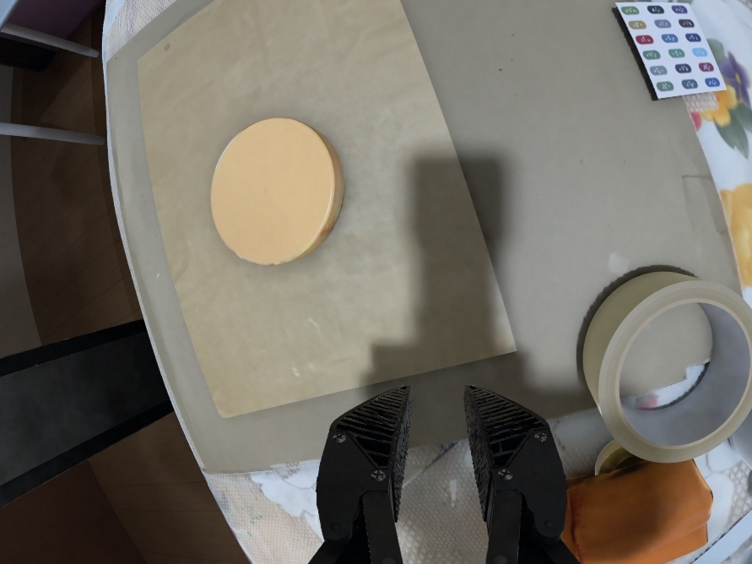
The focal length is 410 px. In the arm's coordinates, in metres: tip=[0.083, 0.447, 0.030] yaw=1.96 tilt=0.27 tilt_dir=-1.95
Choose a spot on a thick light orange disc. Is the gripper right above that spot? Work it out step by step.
Thick light orange disc: at (270, 181)
Where the gripper would land: (452, 361)
Gap right in the image ≈ -0.108 m
Gap up in the image ≈ 0.108 m
Image right, in the arm's axes = (cos(yaw), sin(yaw)) = (cos(1.96), sin(1.96)) = (-0.379, 0.925)
Image up, in the arm's axes = (-sin(yaw), cos(yaw)) = (-0.925, -0.379)
Move = gap right × image right + gap up × image up = -0.108 × (-0.379, 0.925) + 0.108 × (-0.925, -0.379) = (-0.059, -0.141) m
Goal = tip + move = (0.083, 0.447) + (-0.059, -0.141) = (0.024, 0.306) m
Length of the move = √((-0.059)² + (-0.141)²) = 0.153 m
Lined up (within 0.02 m)? 0.153 ≥ 0.02, so no
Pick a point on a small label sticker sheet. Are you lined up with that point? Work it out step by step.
Small label sticker sheet: at (671, 29)
Where the gripper would land: (452, 361)
Gap right in the image ≈ 0.137 m
Gap up in the image ≈ 0.208 m
Image right, in the arm's axes = (cos(yaw), sin(yaw)) = (cos(1.96), sin(1.96)) = (-0.379, 0.925)
Image up, in the arm's axes = (-sin(yaw), cos(yaw)) = (-0.925, -0.379)
Move = gap right × image right + gap up × image up = 0.137 × (-0.379, 0.925) + 0.208 × (-0.925, -0.379) = (-0.244, 0.048) m
Goal = tip + move = (0.083, 0.447) + (-0.244, 0.048) = (-0.161, 0.495) m
Length of the move = √((-0.244)² + 0.048²) = 0.249 m
Lined up (within 0.02 m)? 0.249 ≥ 0.02, so no
